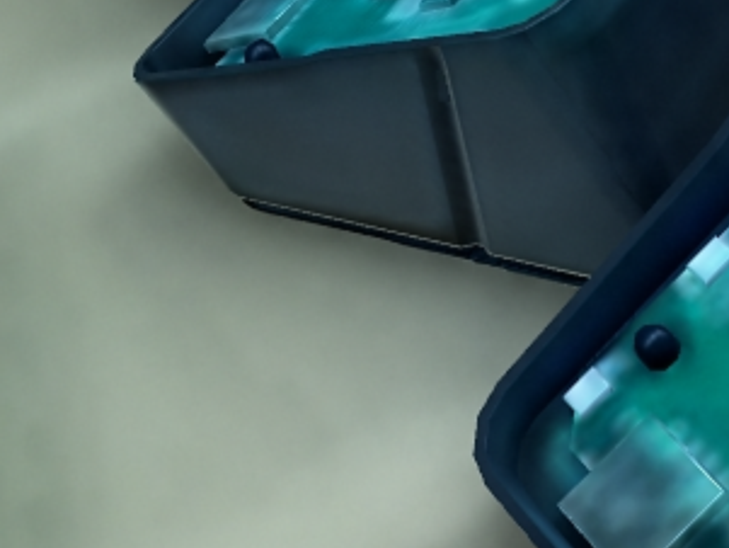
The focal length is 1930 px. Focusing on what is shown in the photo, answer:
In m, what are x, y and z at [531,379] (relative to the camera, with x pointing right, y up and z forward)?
(0.014, -0.009, 0.166)

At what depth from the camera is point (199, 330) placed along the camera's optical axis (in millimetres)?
207

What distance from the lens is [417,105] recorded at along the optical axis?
0.593 feet

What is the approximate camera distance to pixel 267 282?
0.210 m

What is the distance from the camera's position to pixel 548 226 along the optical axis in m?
0.189

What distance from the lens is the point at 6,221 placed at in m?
0.227

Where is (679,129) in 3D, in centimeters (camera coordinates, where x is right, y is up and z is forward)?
(2.9, 1.3, 17.8)

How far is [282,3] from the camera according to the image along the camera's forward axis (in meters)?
0.214

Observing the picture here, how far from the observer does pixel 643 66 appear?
0.171 m

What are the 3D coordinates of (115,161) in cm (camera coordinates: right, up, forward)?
(-3.0, 1.3, 23.1)

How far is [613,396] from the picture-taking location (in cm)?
16.4

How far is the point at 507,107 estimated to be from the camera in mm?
173

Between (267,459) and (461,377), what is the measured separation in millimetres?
21
